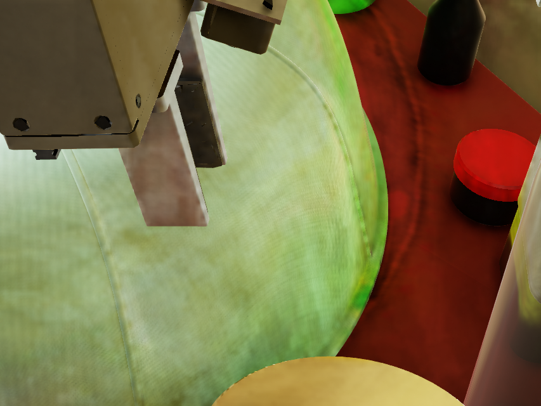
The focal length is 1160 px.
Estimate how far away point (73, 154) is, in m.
0.54
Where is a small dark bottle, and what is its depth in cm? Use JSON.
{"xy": [454, 23], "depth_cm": 80.0}
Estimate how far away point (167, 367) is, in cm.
56.8
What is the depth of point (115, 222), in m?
0.54
